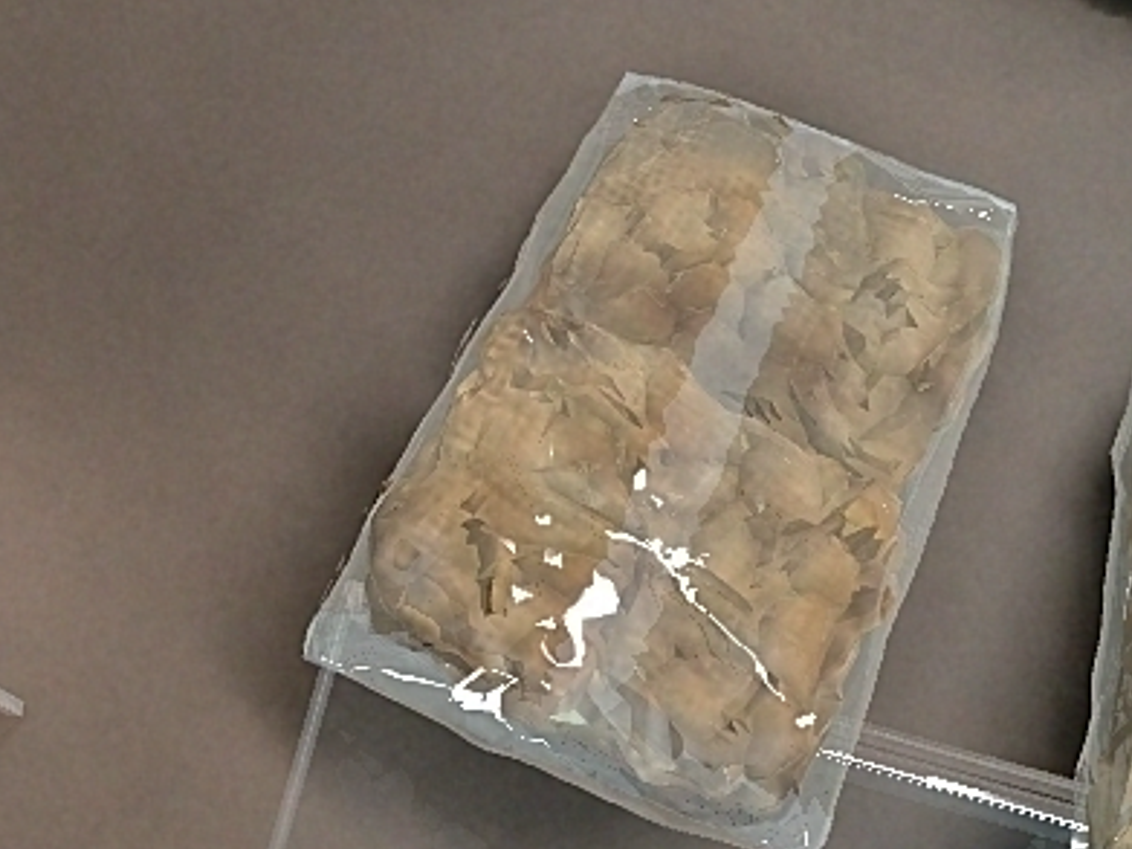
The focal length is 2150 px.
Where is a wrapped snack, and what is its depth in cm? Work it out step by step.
Location: (745, 470)
Endpoints: (451, 366), (923, 545)
Size in pixels = sqrt((923 - 451)^2 + (545 - 366)^2) = 505 px
Physical size: about 6.6 cm
Distance = focal length * physical size / size in pixels = 2150 * 6.6 / 505 = 28.1 cm
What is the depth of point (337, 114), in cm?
34.5
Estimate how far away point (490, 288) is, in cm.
33.8
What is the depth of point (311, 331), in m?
0.33
